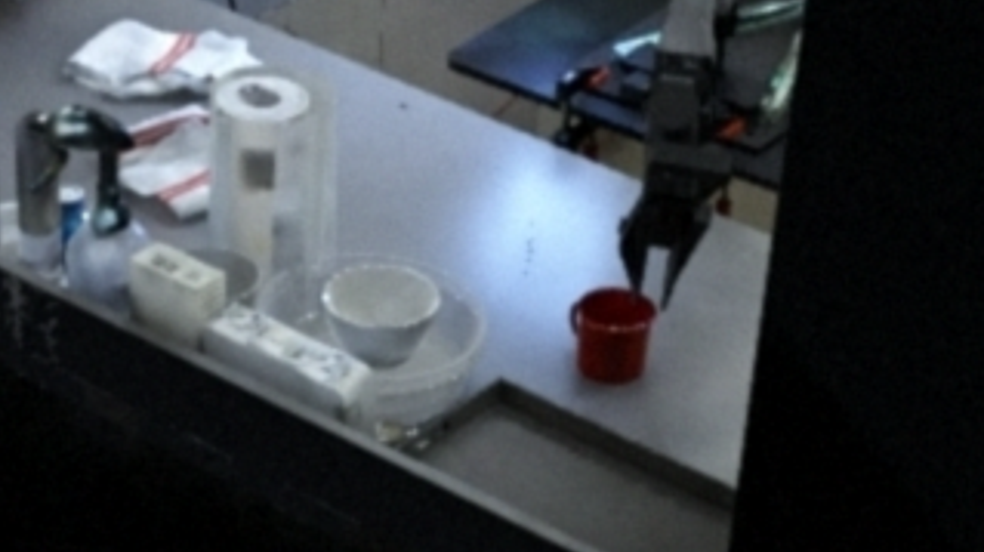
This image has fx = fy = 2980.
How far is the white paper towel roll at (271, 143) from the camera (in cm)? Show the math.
True size ≈ 24.3 cm
Edge pixels: (271, 62), (271, 277)
Size in the image = 277 - 62 = 215 px
Distance from the camera = focal length · true size / size in the image = 2980 · 24.3 / 215 = 336.8 cm
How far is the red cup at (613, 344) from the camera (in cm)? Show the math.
True size ≈ 11.7 cm
Edge pixels: (613, 286), (613, 384)
Size in the image = 384 - 286 = 98 px
Distance from the camera = focal length · true size / size in the image = 2980 · 11.7 / 98 = 355.8 cm
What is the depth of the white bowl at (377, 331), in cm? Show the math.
True size ≈ 12.0 cm
Edge pixels: (326, 317), (434, 317)
Size in the image = 434 - 326 = 108 px
Distance from the camera = focal length · true size / size in the image = 2980 · 12.0 / 108 = 331.1 cm
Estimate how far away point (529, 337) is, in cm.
346.5
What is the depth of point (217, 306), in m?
3.25
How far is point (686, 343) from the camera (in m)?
3.46
